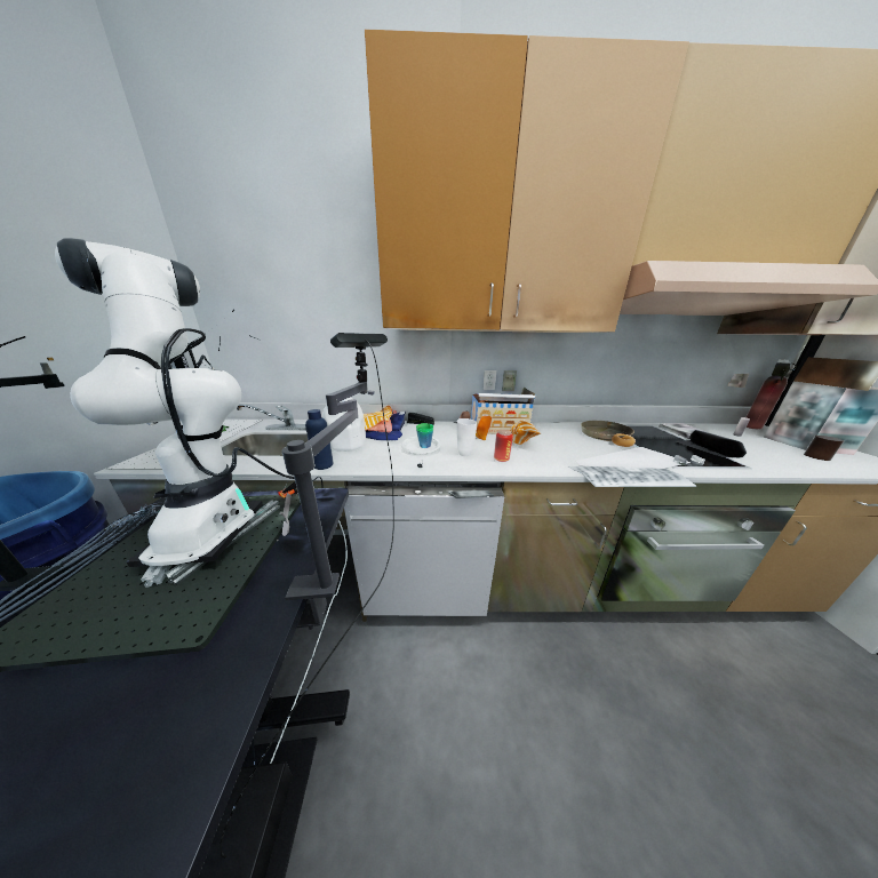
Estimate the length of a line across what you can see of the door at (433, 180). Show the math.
Real size ≈ 45.6 cm
Edges: (374, 178), (513, 183)
Size in the image = √((513 - 374)² + (183 - 178)²) = 139 px
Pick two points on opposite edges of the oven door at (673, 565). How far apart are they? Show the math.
Real size ≈ 64.9 cm
Edges: (610, 564), (756, 567)
Size in the image = √((756 - 610)² + (567 - 564)²) = 146 px
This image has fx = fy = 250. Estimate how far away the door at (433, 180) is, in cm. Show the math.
Depth = focal length × real size / size in the image = 250 × 45.6 / 139 = 82.0 cm
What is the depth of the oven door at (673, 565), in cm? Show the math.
Depth = focal length × real size / size in the image = 250 × 64.9 / 146 = 111.1 cm
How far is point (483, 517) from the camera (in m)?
0.995
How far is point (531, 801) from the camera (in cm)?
79.8
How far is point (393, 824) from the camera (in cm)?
75.8
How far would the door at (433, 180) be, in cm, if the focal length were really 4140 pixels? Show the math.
Depth = focal length × real size / size in the image = 4140 × 45.6 / 139 = 1358.2 cm
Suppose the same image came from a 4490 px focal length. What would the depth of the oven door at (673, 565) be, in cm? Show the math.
Depth = focal length × real size / size in the image = 4490 × 64.9 / 146 = 1995.9 cm
